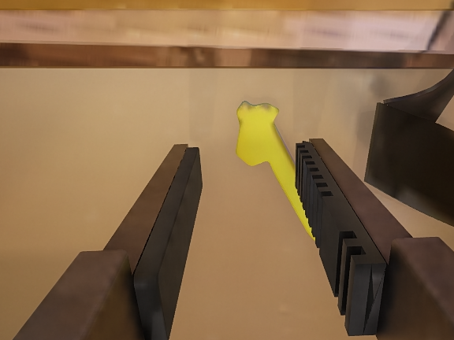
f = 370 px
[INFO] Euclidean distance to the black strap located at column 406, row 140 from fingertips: 4.5 centimetres.
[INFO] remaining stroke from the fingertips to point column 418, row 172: 0.8 centimetres.
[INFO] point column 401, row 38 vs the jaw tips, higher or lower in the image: Higher.
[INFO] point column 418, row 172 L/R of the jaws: Right.
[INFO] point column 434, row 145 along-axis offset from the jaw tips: 1.2 centimetres.
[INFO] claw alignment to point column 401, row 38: Right: 4.4 centimetres; up: 3.0 centimetres.
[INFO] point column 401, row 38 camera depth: 10.5 centimetres.
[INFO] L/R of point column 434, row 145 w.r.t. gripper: Right.
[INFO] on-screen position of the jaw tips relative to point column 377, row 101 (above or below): Below.
